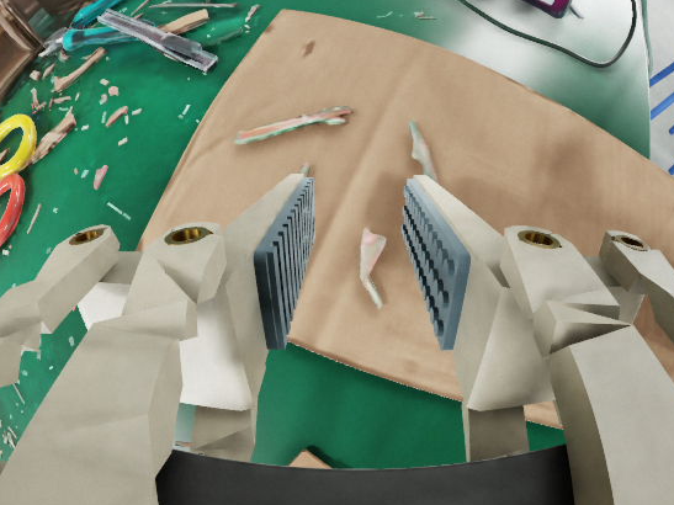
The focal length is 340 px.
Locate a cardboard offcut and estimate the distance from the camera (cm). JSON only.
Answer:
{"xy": [80, 73], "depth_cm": 18.3}

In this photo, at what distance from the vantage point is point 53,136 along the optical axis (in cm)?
16.7

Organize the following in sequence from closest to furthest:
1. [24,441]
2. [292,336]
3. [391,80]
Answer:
[24,441]
[292,336]
[391,80]

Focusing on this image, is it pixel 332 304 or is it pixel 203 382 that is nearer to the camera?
pixel 203 382

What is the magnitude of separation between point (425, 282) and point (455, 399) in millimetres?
79

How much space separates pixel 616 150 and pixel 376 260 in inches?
6.60

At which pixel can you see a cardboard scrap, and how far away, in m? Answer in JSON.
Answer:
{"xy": [367, 262], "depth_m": 0.132}

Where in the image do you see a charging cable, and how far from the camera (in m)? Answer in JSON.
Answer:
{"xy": [645, 9], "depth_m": 0.123}

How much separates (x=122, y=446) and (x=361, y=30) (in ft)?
0.687

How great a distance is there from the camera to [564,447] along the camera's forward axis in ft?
0.054

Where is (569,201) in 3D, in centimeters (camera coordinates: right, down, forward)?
(11.7, -2.6, 14.1)

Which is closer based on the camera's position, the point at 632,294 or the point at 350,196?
the point at 632,294

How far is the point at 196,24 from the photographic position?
0.183m

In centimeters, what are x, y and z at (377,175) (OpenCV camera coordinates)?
(1.8, -3.4, 14.6)

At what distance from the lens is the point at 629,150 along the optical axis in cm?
14.9

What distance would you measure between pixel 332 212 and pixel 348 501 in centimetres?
13.1

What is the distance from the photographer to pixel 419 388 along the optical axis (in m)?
0.123

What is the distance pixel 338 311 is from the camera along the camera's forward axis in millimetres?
132

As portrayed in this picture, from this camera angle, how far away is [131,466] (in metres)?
0.014

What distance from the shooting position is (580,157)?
14.8 centimetres

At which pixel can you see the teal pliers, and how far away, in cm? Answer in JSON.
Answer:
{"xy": [78, 36], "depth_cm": 18.1}
